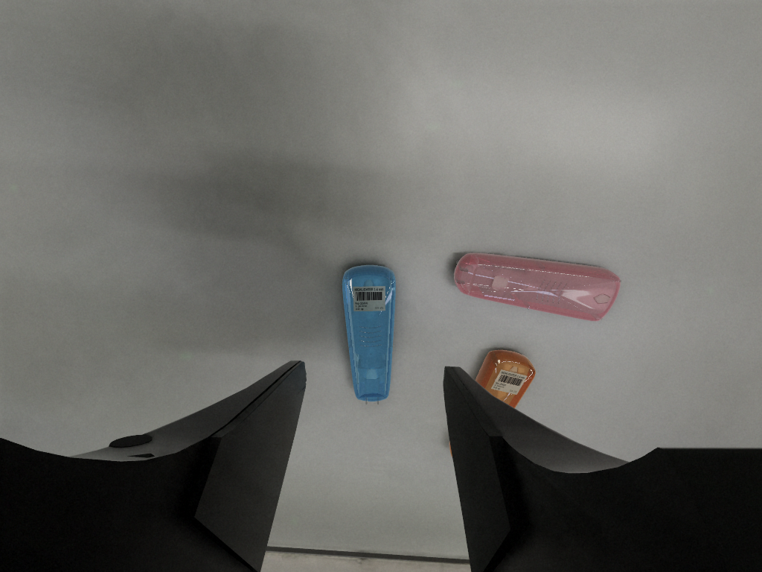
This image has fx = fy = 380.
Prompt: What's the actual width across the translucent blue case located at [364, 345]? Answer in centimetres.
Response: 2.6 cm

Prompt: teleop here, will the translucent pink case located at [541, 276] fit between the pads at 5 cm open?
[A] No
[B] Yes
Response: B

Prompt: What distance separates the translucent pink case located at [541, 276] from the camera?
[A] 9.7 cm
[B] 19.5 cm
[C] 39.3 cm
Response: B

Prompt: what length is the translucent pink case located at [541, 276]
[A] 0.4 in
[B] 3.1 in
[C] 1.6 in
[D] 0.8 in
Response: B

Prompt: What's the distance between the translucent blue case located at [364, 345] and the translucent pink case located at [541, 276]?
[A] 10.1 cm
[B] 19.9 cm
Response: A

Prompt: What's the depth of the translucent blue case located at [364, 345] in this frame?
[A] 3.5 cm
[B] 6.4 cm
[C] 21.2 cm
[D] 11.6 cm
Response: C

